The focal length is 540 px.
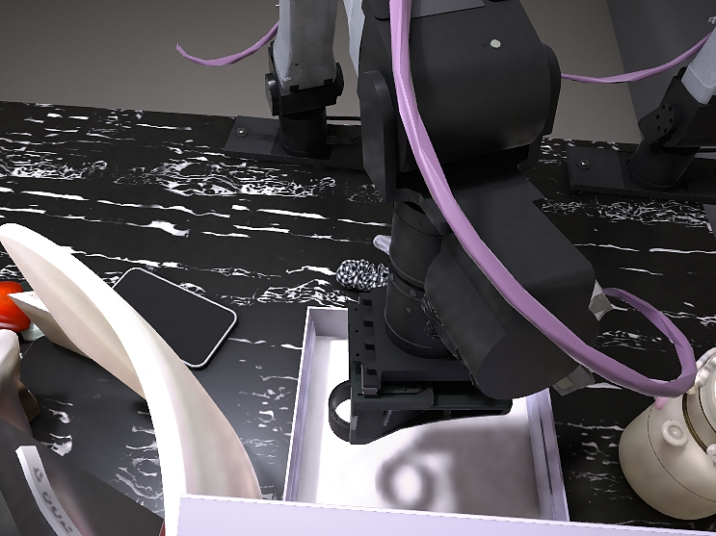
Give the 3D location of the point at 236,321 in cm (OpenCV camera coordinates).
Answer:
(-13.0, 5.8, 57.8)

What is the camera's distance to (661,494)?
445 millimetres

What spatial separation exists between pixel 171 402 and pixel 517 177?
20.4 centimetres

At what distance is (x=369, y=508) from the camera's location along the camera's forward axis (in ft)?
0.63

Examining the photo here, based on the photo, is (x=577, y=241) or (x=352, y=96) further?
(x=352, y=96)

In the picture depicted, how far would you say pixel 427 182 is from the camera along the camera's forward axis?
18.1cm

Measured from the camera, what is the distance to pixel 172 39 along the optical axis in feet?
5.57

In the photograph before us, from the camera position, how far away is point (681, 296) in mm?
606

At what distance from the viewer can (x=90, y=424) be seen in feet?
1.70

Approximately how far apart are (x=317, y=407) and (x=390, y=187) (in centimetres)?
33.1

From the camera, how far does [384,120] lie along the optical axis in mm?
227

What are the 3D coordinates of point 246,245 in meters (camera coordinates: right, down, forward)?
(-0.134, -0.027, 0.647)

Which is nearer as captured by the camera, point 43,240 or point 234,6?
point 43,240

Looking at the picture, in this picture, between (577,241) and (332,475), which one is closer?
(332,475)

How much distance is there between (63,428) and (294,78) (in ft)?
1.38

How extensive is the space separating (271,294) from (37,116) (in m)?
0.48

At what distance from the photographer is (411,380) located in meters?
0.33
